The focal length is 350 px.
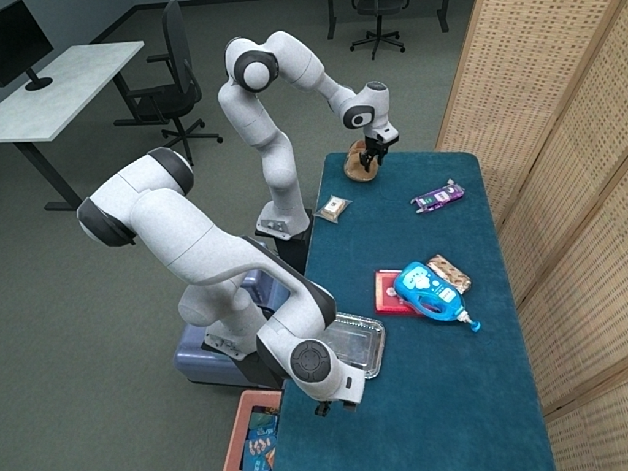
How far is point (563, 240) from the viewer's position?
137.2 cm

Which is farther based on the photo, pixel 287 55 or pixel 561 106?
pixel 561 106

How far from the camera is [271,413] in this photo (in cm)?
151.2

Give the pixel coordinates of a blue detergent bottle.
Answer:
[406, 284]

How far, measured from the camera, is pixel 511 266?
1876 millimetres

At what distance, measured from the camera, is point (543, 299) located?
1.53m

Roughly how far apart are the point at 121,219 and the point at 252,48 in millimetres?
585

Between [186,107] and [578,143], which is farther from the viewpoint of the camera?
[186,107]

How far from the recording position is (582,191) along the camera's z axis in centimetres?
126.3

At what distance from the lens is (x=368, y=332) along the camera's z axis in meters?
1.14

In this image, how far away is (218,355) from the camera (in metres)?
1.44

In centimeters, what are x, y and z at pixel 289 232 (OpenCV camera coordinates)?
(-10.0, -1.1, 139.6)

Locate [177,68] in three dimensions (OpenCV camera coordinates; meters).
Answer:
(-0.978, -1.197, 2.484)

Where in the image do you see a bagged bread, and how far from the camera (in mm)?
[333,202], 1474 mm

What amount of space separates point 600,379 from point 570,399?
0.727 ft

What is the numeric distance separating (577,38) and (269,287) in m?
1.49

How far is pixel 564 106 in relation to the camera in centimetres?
143.7

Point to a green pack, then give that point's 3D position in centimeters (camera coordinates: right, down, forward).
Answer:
(262, 418), at (-22.5, 79.3, 150.2)

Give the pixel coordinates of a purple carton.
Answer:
[454, 194]

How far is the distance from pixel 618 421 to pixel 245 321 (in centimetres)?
117.6

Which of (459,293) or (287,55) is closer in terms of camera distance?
(287,55)
